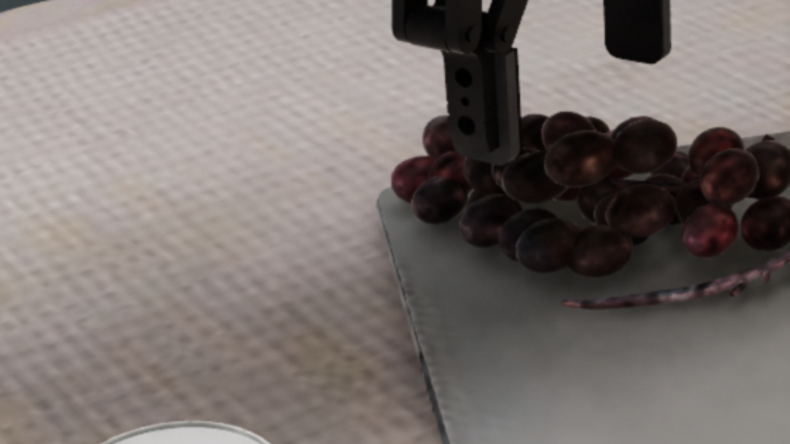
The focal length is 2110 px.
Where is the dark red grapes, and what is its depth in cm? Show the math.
Position in the image: (544, 241)
Opposite edges: (396, 194), (780, 194)
Size in the image = 780 - 396 = 384 px
True size: about 13.4 cm
Depth = focal length * true size / size in the image = 2110 * 13.4 / 384 = 73.6 cm
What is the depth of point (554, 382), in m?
0.624
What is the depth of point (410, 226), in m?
0.733
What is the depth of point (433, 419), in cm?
63.5
